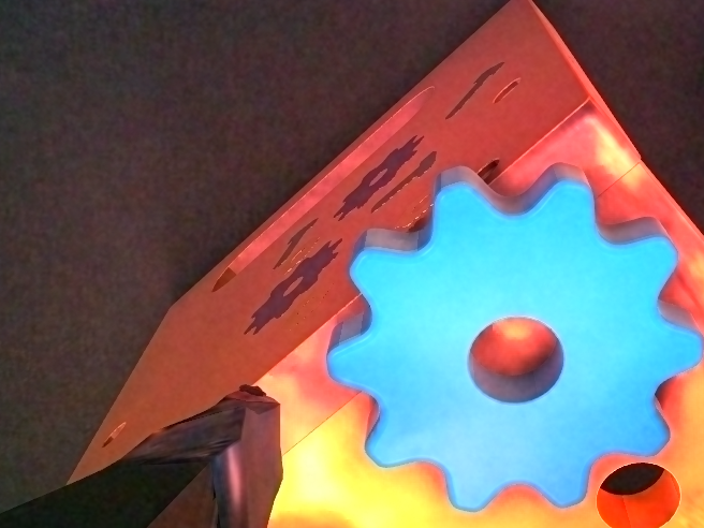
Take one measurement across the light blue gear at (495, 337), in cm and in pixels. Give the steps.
True size ≈ 5.3 cm
Endpoints: (328, 343), (699, 330)
Size in the image = √((699 − 328)² + (343 − 330)²) = 371 px
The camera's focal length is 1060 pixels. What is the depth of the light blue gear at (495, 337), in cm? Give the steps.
Depth = focal length × true size ÷ size in the image = 1060 × 5.3 ÷ 371 = 15.1 cm
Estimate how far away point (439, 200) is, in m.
0.14
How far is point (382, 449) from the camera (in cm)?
15.6
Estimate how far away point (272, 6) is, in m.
0.26
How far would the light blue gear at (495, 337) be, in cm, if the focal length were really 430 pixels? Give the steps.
Depth = focal length × true size ÷ size in the image = 430 × 5.3 ÷ 371 = 6.1 cm
